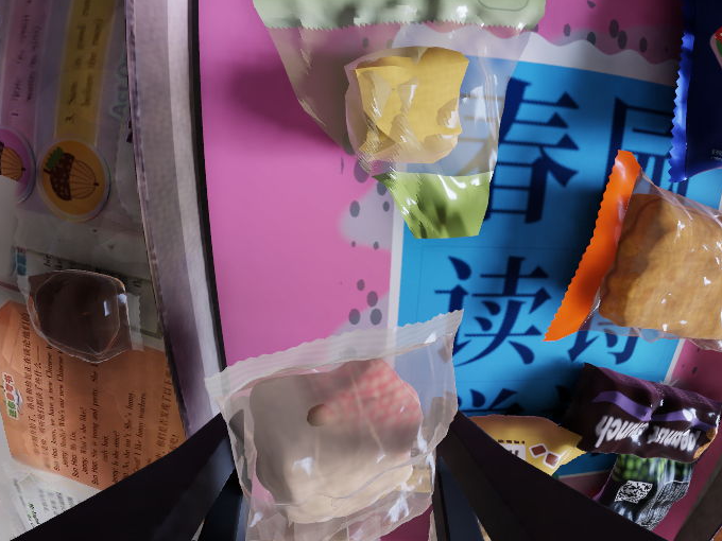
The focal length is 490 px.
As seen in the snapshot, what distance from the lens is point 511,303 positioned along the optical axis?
0.151 meters

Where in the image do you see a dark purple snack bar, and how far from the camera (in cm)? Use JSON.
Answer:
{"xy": [682, 420], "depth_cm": 14.9}

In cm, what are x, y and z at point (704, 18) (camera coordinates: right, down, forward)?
(9.4, -6.9, 9.9)

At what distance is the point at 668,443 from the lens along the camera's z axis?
0.501ft

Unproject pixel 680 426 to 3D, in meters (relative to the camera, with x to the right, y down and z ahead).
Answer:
(0.120, 0.058, 0.150)

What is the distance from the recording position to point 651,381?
16.1cm

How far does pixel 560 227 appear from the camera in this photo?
0.141m

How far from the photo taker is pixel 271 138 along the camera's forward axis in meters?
0.128

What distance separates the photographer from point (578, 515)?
0.187 ft

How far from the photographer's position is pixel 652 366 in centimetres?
16.5

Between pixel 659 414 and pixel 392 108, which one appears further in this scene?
pixel 659 414

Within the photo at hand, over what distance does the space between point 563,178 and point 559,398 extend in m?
0.084

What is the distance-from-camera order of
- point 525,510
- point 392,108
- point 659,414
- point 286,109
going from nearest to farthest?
point 525,510 → point 392,108 → point 286,109 → point 659,414

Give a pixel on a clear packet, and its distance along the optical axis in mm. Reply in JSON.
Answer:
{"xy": [329, 463], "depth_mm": 81}

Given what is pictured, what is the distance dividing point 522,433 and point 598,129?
0.104 metres

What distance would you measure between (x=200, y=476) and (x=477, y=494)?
46 millimetres

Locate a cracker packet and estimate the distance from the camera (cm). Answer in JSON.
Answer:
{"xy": [659, 262], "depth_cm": 11.8}

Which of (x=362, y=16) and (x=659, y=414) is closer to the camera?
(x=362, y=16)

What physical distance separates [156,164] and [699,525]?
282 mm

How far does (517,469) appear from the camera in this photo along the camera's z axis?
0.073 metres
